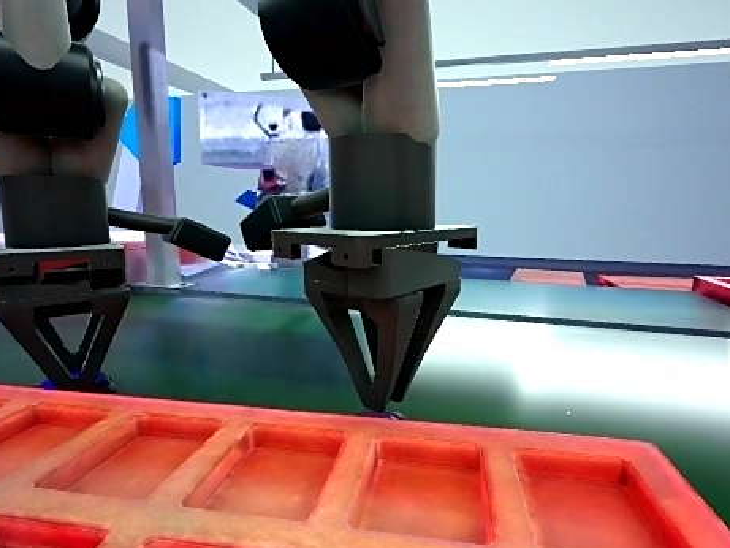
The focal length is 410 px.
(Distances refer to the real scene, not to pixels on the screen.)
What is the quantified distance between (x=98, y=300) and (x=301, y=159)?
597 millimetres

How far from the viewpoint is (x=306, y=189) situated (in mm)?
818

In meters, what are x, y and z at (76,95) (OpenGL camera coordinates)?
(-0.164, 0.103, -0.241)

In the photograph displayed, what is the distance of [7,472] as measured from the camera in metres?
0.19

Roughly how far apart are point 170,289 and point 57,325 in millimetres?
172

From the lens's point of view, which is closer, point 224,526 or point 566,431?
point 224,526

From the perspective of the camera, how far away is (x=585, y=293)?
2.000 ft

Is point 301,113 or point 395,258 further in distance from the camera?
point 301,113

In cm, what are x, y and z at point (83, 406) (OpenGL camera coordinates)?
(-14.6, -6.8, -22.2)

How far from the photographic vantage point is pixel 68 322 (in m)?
0.49

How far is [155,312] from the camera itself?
535mm

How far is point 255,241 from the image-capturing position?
0.27 m

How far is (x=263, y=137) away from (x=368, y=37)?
0.74 metres

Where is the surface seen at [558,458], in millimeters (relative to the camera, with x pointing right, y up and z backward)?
(85, -80, -175)

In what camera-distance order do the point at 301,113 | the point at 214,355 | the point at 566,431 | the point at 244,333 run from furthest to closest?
1. the point at 301,113
2. the point at 244,333
3. the point at 214,355
4. the point at 566,431

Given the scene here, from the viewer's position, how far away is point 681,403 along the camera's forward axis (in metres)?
0.28

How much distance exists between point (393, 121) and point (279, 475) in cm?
16.5

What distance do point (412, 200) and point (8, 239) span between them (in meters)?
0.26

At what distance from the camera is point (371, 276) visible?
174 millimetres

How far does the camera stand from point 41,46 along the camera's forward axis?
0.747ft

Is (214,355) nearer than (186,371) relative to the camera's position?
No

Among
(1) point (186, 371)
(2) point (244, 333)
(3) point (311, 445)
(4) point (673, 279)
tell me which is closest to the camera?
(3) point (311, 445)
